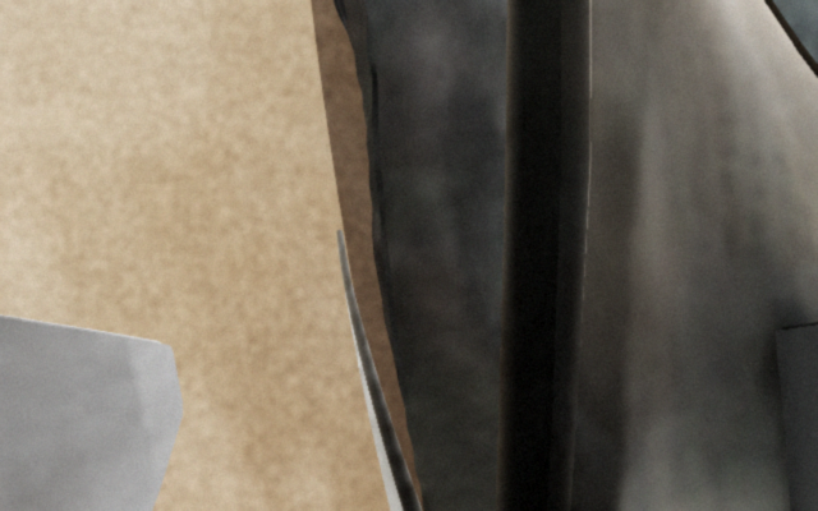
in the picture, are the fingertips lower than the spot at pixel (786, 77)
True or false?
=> True.
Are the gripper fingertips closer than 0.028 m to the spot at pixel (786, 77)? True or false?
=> False.
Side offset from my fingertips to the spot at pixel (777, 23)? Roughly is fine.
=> Right: 0.05 m.
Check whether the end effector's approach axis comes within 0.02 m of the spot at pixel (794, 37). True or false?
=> False.
